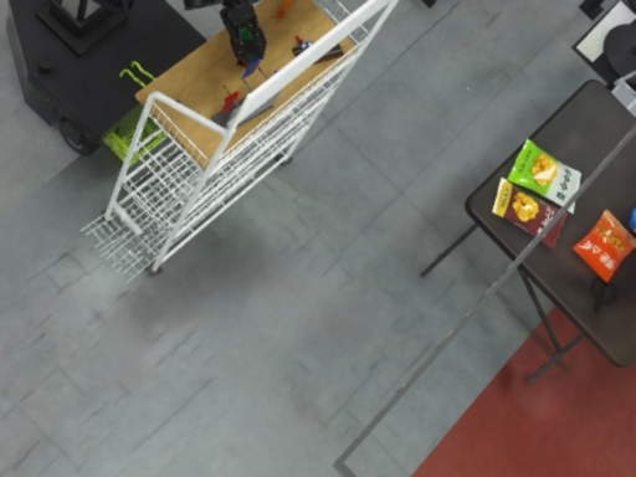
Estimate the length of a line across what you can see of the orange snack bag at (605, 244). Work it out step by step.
Real span ≈ 14.2 cm
Endpoints: (590, 231), (622, 259)
Apparent span = sqrt((622 - 590)^2 + (259 - 231)^2) = 43 px
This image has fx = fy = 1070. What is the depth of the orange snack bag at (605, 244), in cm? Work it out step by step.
Depth = focal length * real span / apparent span = 1070 * 14.2 / 43 = 353.3 cm
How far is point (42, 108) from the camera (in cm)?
385.1
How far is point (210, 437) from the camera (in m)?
3.738
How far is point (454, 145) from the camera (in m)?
4.443
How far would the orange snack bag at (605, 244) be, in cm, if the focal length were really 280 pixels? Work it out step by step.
Depth = focal length * real span / apparent span = 280 * 14.2 / 43 = 92.5 cm
